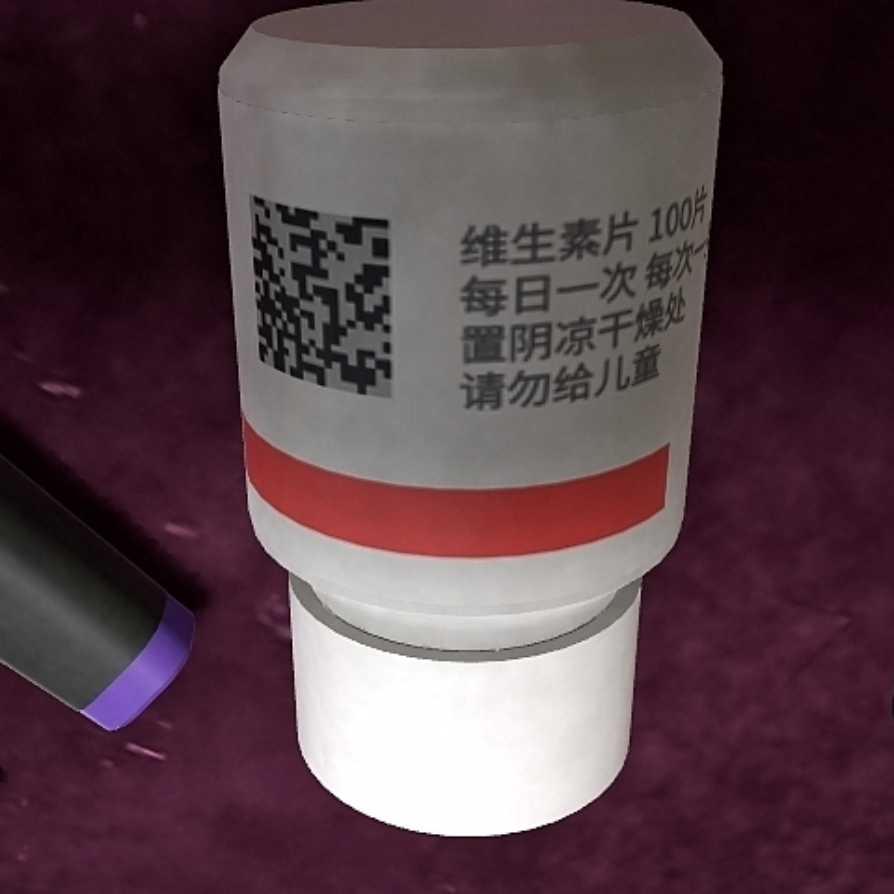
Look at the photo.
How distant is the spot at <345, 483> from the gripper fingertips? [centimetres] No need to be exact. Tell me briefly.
About 2 cm.
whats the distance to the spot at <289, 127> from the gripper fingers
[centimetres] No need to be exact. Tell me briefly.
It measures 3 cm.
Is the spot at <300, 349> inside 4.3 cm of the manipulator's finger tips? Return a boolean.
true
